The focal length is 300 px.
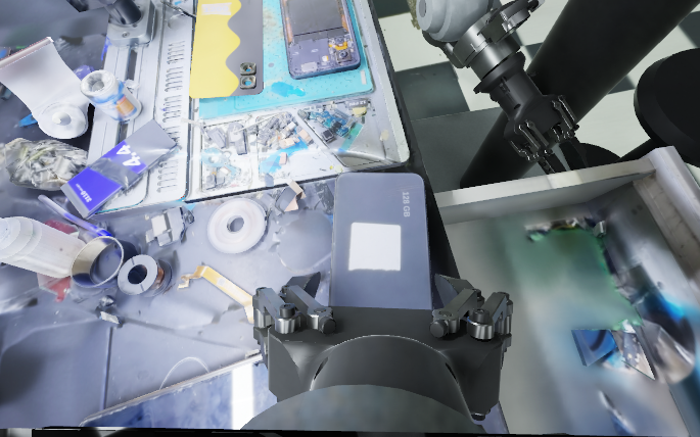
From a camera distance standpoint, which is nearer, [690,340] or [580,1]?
[690,340]

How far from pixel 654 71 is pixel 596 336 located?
2.574 feet

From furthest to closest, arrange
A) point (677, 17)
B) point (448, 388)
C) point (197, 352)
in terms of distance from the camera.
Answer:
point (677, 17) > point (197, 352) > point (448, 388)

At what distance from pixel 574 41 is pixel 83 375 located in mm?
653

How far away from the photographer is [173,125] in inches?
12.14

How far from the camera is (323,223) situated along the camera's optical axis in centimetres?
27.7

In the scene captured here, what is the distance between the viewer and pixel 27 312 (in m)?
0.27

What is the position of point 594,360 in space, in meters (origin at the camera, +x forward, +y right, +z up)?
(0.331, 0.267, -0.155)

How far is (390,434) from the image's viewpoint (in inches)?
0.59

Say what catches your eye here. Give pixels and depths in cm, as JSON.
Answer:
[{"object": "grey electronic component", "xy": [172, 223], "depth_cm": 28.4}, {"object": "white bottle", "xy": [30, 253], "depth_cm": 23.9}, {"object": "whitish spool", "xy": [259, 220], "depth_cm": 27.6}]

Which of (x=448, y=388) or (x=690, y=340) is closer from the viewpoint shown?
(x=448, y=388)

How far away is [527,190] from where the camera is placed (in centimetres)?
31.6

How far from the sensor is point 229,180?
0.29m

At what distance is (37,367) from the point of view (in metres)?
0.26

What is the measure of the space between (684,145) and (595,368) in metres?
0.68

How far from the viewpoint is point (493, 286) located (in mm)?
370

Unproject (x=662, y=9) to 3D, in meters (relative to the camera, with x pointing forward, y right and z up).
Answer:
(0.325, 0.351, 0.235)

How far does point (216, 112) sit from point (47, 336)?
0.792 feet
